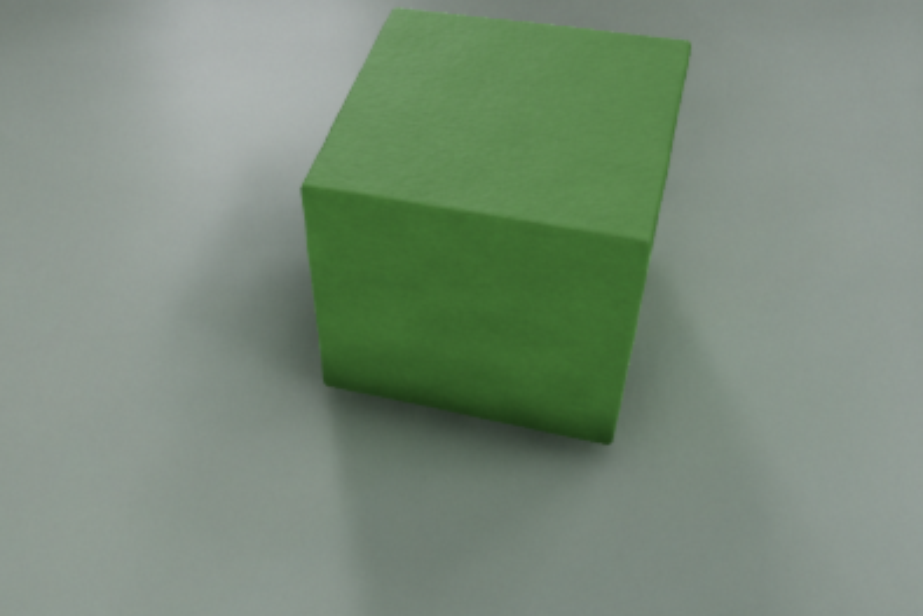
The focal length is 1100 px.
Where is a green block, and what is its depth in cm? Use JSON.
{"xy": [493, 155], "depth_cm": 11.2}
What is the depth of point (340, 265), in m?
0.117
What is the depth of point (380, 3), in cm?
19.1
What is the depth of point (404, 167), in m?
0.112
